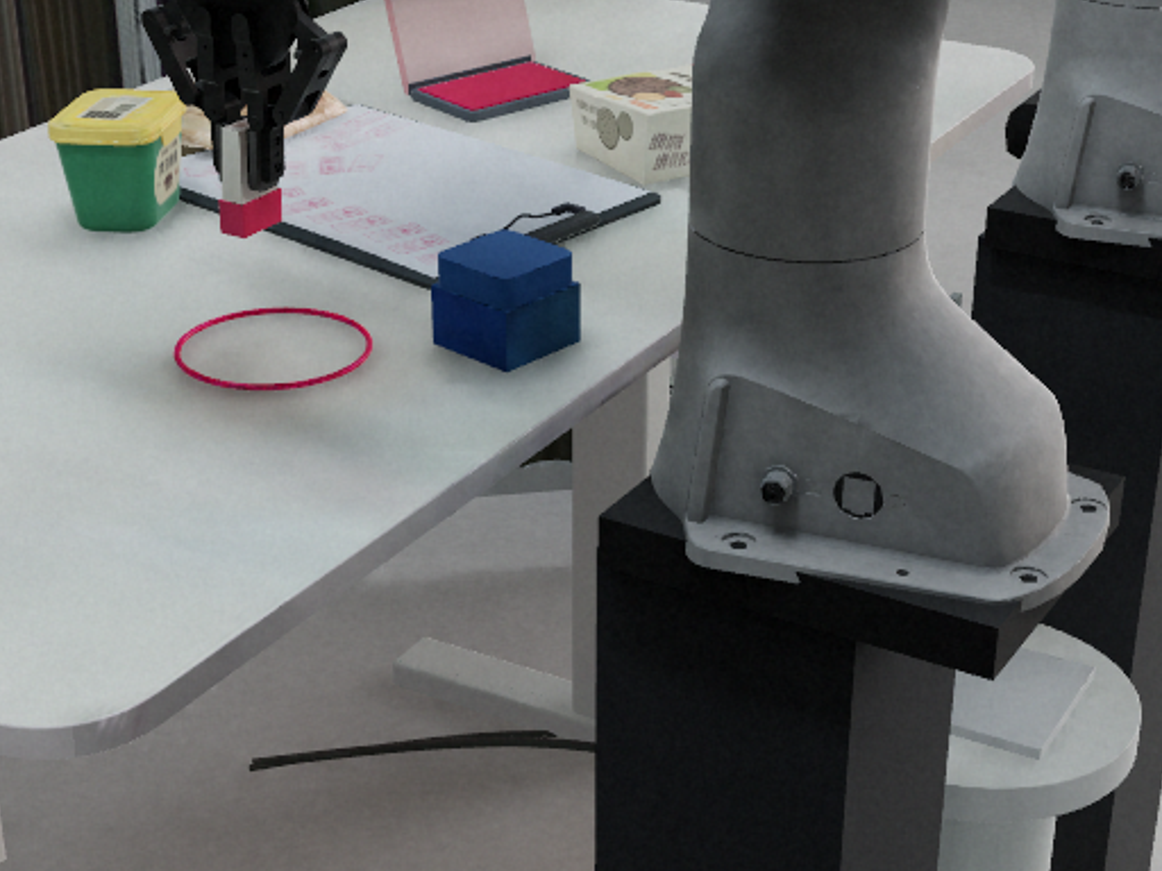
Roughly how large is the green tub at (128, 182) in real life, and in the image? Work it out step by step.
True span ≈ 7.7 cm
Opposite edges: (68, 190), (179, 180)
Span in the image = √((179 − 68)² + (190 − 180)²) = 111 px
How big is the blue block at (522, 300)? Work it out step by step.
True span ≈ 8.7 cm
Opposite edges: (431, 300), (580, 300)
Span in the image = 580 − 431 = 149 px
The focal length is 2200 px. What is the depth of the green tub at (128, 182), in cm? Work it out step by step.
Depth = focal length × true span / span in the image = 2200 × 7.7 / 111 = 152.6 cm
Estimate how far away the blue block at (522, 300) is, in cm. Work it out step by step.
Depth = focal length × true span / span in the image = 2200 × 8.7 / 149 = 128.5 cm
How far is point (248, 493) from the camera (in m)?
1.127
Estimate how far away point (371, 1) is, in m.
1.982
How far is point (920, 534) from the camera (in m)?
1.000
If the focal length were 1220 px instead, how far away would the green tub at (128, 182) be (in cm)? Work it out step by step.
Depth = focal length × true span / span in the image = 1220 × 7.7 / 111 = 84.6 cm
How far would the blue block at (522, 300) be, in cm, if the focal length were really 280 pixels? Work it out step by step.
Depth = focal length × true span / span in the image = 280 × 8.7 / 149 = 16.3 cm
